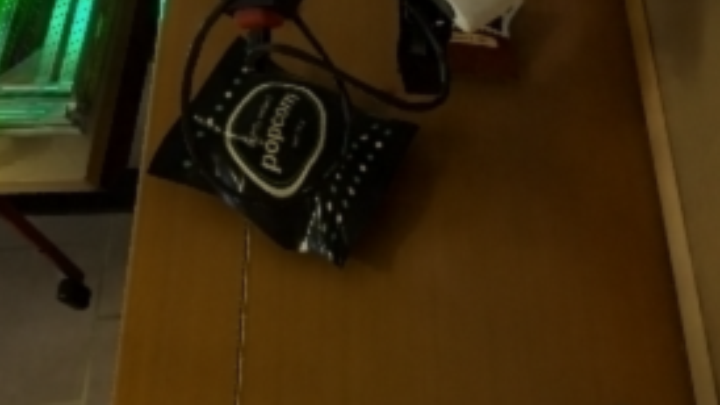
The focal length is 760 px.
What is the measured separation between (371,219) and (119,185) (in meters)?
1.028

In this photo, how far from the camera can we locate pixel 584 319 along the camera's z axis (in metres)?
0.516

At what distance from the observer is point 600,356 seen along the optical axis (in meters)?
0.503

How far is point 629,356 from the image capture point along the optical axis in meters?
0.499

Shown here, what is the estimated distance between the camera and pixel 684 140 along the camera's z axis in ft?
1.603

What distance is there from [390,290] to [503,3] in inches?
9.21

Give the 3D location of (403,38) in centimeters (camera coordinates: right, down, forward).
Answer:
(3.0, -10.5, 49.4)

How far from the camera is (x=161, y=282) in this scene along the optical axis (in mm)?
584

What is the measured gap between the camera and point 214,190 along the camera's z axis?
57.3cm

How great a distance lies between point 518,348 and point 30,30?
0.620 metres

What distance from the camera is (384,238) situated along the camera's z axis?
0.569 meters

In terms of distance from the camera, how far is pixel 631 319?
1.671 ft

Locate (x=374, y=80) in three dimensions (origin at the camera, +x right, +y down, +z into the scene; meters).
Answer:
(0.016, -0.098, 0.631)

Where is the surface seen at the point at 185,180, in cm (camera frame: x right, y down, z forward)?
(-11.5, -1.5, 57.6)

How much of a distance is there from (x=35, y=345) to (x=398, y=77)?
117.2 cm

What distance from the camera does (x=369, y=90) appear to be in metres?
0.418
